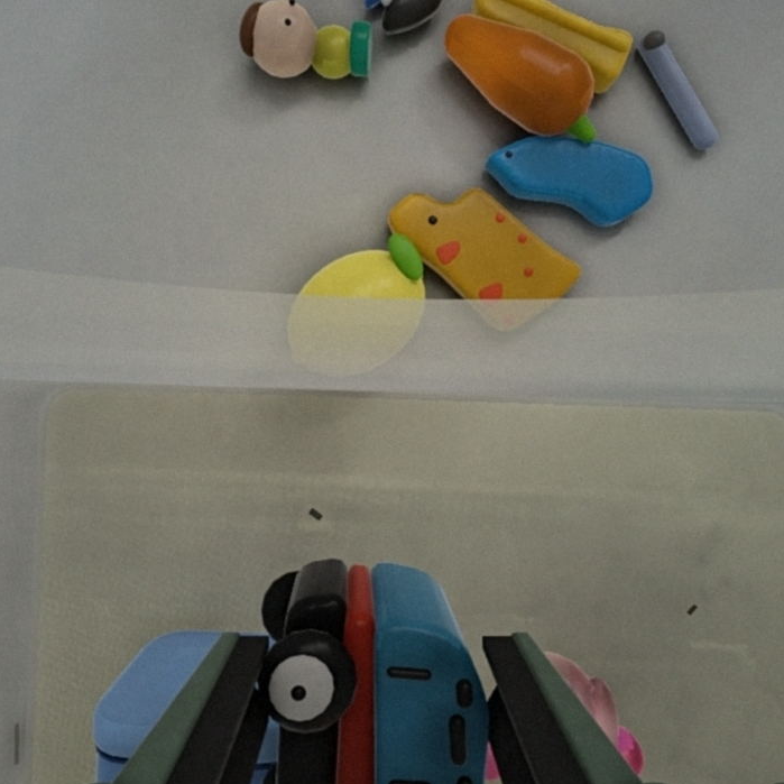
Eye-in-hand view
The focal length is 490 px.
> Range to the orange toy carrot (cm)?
~19.4 centimeters
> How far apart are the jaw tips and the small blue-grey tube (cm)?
~24.3 centimeters
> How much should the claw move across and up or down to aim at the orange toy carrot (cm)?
Right: 4.7 centimeters / up: 20.3 centimeters
